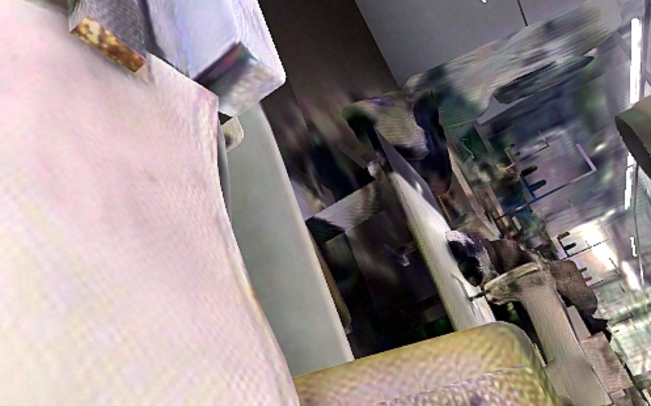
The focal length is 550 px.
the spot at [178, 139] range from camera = 155 mm
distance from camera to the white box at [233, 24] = 187 mm
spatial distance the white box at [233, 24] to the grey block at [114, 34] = 50 mm
